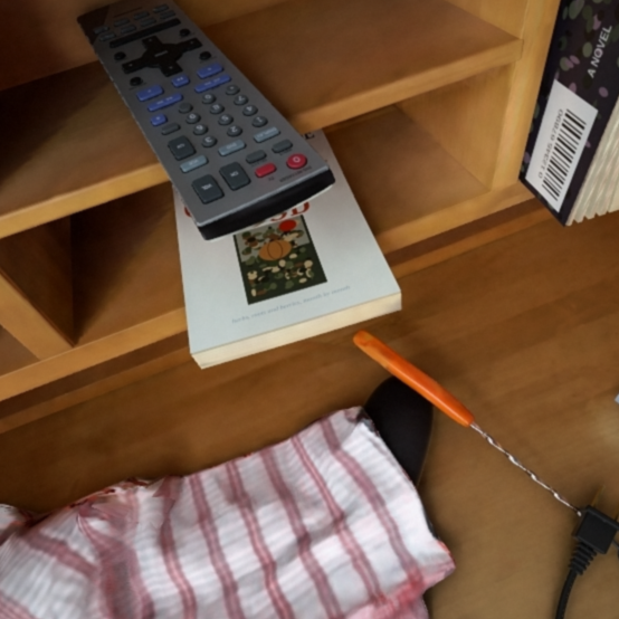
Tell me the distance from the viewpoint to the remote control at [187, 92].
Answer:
Maybe 19.6 cm.
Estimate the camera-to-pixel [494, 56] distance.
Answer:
21.1 cm.
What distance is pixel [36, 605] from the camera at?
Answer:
26.8 cm, roughly.
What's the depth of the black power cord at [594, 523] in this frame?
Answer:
Estimated at 27.0 cm.
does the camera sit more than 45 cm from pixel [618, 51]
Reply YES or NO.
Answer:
NO
